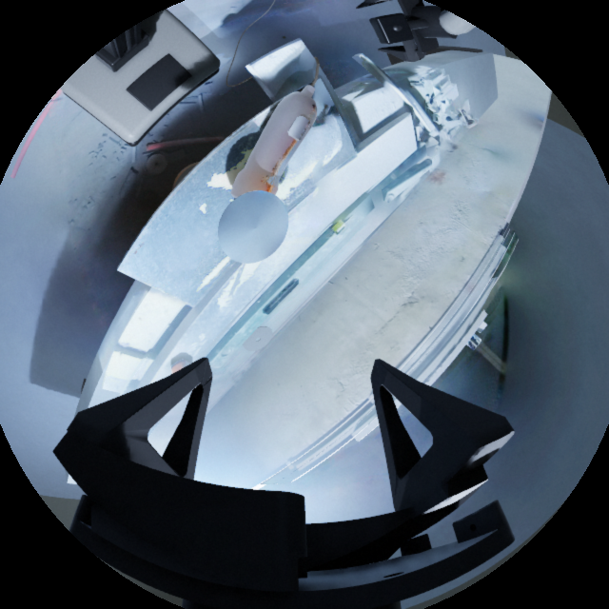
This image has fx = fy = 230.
In the image, to point at the spot at (225, 146), up or down for the end effector?
Options: down | up
up
Where is the spot at (201, 179) vertically relative to where my hand is pointing, in the wrist camera image?
Options: up 133 mm | down 133 mm
up 133 mm
How deep is the spot at (225, 146) relative to the fingertips, in the gripper's pointing direction?
Options: 288 mm | 173 mm
288 mm
Could you estimate how far the long pale strip at (219, 300) is from the camera?
Options: 1563 mm | 864 mm | 477 mm
477 mm
